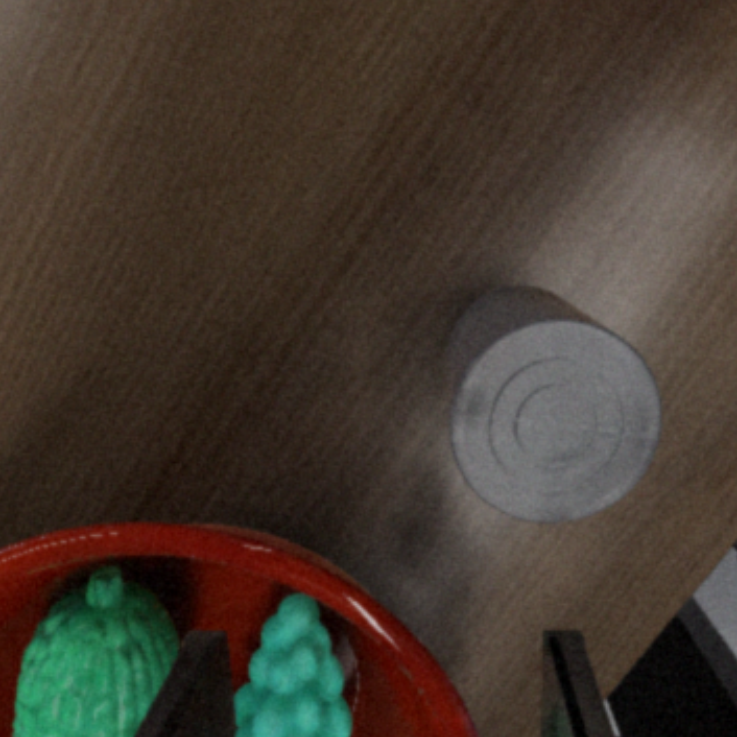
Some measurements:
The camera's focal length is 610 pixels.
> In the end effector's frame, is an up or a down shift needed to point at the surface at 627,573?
To aim directly at the surface at 627,573, the end effector must shift, in its own frame, down.
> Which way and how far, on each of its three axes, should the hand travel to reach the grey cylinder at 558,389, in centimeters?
It needs 3.3 cm right, 4.6 cm up and 2.1 cm forward.
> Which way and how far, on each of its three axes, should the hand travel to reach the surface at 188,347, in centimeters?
It needs 6.3 cm left, 4.0 cm up and 8.1 cm forward.
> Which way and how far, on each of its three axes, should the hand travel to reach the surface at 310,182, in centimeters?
It needs 2.6 cm left, 8.7 cm up and 8.2 cm forward.
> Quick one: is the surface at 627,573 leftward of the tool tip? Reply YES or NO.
NO
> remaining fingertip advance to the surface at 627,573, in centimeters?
7.9 cm forward.
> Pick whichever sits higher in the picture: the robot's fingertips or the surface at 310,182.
The surface at 310,182 is higher in the picture.
